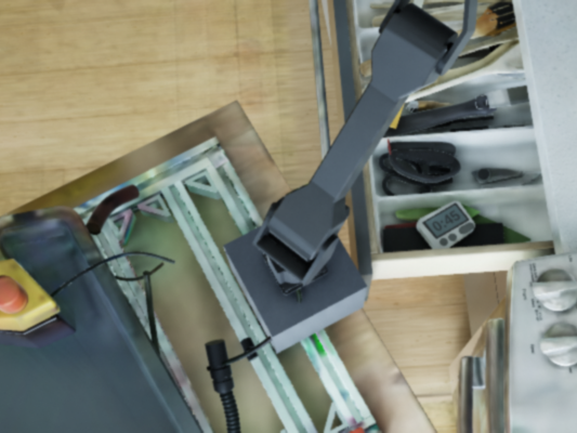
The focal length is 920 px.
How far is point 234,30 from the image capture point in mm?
2342

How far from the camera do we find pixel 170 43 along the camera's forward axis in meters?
2.336

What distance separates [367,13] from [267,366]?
0.596 metres

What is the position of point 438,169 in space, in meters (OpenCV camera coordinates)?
(0.226, -0.071, 1.394)

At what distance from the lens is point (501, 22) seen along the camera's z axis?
56.53 inches

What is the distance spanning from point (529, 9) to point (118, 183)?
662 millimetres

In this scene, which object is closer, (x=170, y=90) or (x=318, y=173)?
(x=318, y=173)

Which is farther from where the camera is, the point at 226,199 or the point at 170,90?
the point at 170,90

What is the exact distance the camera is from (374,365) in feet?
4.367

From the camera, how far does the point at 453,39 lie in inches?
38.45

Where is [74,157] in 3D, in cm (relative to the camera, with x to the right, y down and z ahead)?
(-52.5, -14.4, 224.7)

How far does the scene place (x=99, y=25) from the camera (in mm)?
2360

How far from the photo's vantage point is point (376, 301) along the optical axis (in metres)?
2.111

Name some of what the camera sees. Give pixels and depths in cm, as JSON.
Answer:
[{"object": "wooden utensil", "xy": [511, 33], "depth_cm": 142.2}, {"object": "digital timer", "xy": [443, 233], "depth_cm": 134.3}, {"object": "range knob", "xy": [559, 298], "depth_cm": 115.9}]

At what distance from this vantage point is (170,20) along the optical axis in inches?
92.83

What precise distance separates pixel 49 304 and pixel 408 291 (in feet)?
3.836

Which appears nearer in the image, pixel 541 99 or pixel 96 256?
pixel 96 256

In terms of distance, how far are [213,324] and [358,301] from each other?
228 millimetres
